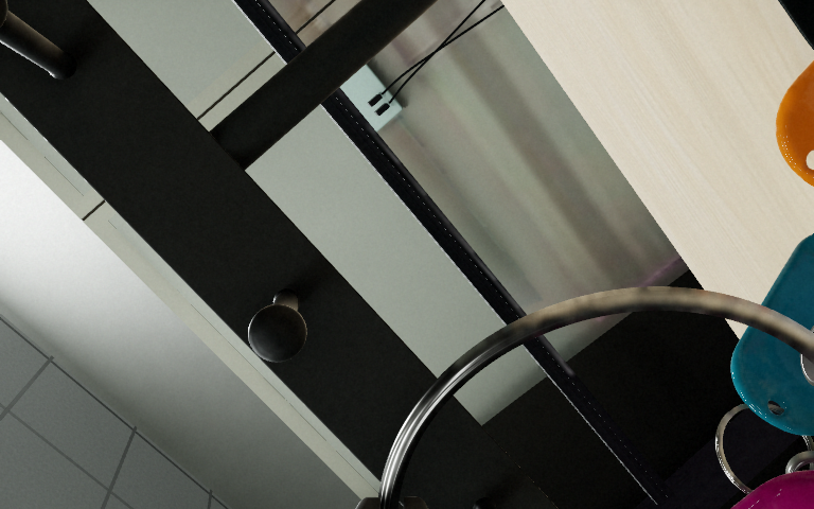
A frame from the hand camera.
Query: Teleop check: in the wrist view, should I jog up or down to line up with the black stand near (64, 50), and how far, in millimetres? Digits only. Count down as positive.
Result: -75
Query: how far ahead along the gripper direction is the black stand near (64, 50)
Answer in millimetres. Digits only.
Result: 51
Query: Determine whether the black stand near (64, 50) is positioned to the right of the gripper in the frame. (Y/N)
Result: N
